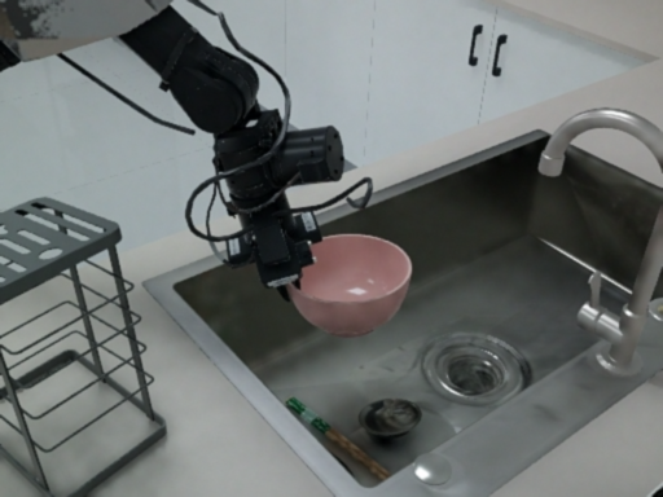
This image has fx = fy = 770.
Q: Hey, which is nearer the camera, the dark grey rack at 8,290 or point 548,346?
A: The dark grey rack at 8,290.
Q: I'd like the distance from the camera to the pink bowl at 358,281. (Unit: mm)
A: 973 mm.
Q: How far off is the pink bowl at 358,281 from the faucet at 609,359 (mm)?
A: 312 mm.
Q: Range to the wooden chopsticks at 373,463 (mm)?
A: 930 mm.
